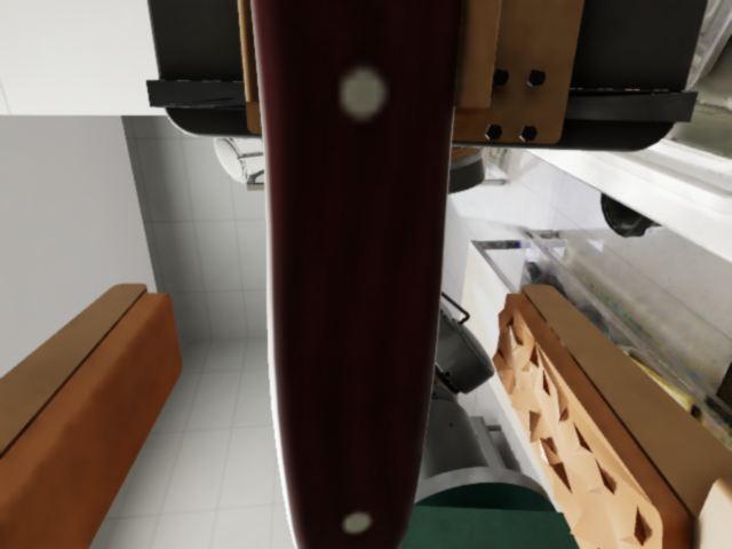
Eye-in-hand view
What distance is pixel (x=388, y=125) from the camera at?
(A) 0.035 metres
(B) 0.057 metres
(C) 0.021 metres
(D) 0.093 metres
B
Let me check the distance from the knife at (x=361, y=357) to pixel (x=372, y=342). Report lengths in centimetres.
0.3 centimetres
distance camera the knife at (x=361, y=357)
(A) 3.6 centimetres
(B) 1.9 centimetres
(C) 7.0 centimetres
C
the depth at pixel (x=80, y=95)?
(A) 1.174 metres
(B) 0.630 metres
A
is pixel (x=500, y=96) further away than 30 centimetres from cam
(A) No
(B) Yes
A
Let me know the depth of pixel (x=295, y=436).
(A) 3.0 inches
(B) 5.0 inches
A
